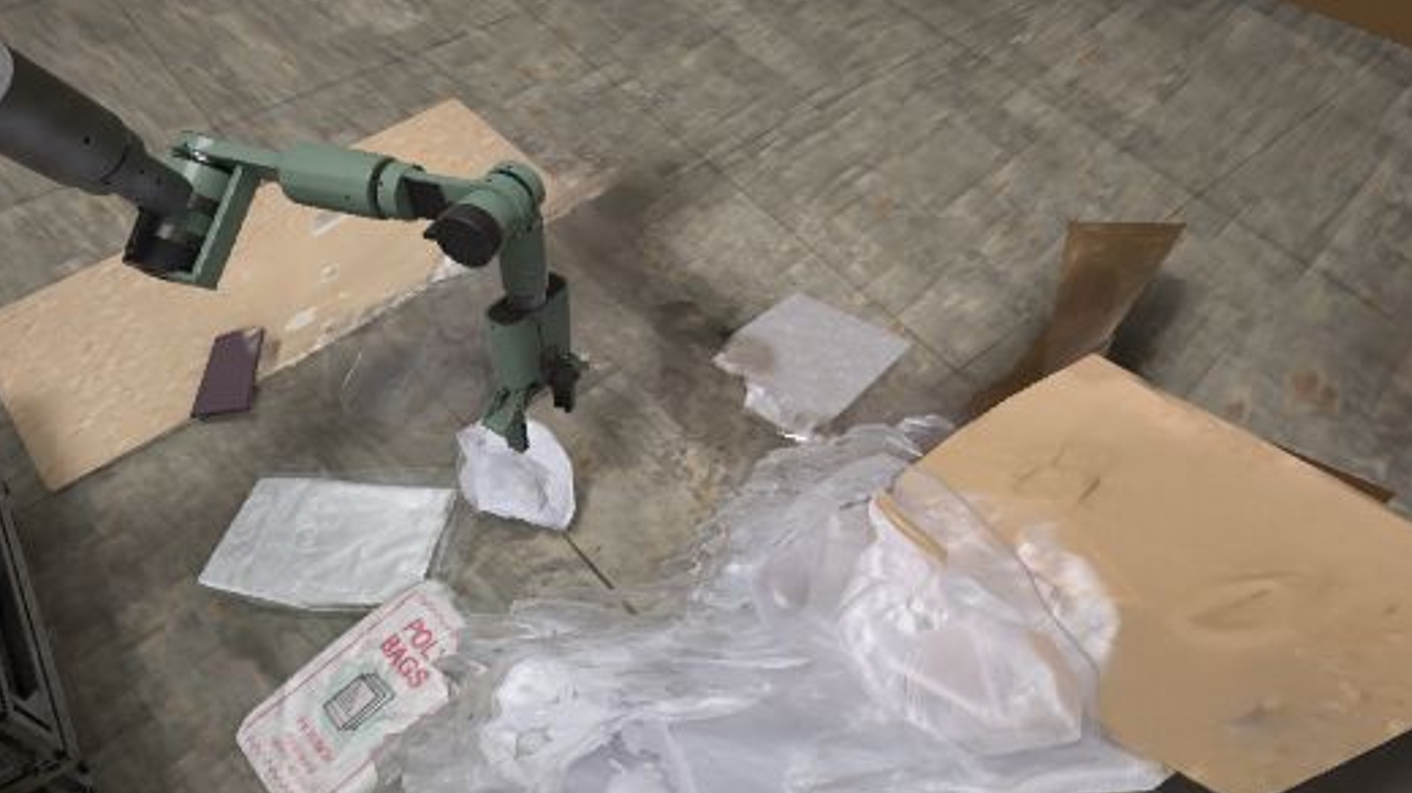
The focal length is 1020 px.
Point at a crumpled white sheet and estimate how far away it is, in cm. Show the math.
Pixel: (547, 490)
Edge pixels: (459, 478), (572, 472)
Size in the image = sqrt((572 - 459)^2 + (478 - 472)^2) = 113 px
Physical size ≈ 14.2 cm
Distance from the camera = focal length * physical size / size in the image = 1020 * 14.2 / 113 = 128.2 cm
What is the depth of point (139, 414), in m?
1.351
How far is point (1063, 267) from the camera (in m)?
1.623
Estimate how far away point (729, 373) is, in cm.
143.4
